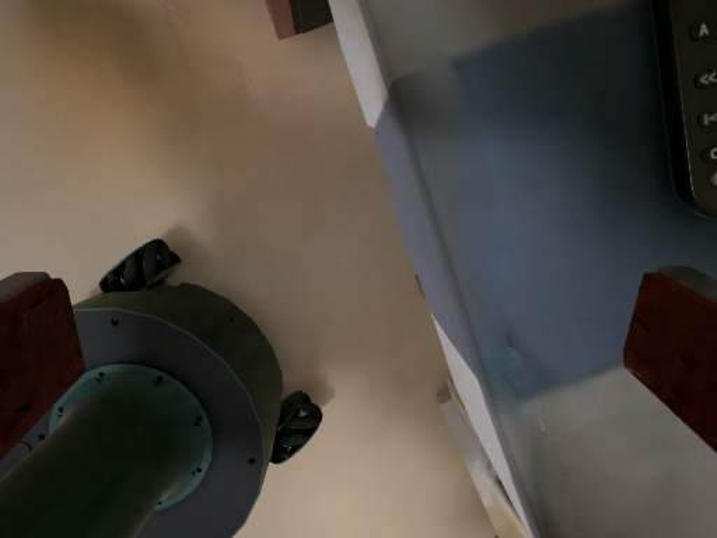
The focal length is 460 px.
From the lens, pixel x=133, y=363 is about 68.7 cm away.
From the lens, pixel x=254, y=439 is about 72.0 cm away.
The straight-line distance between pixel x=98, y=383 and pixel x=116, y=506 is 22.0 cm.
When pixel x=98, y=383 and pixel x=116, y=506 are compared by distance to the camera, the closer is pixel x=116, y=506.
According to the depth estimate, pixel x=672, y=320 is 6.3 cm from the camera.
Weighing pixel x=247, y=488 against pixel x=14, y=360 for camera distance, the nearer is pixel x=14, y=360.
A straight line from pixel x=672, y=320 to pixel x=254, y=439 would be 73.6 cm long.
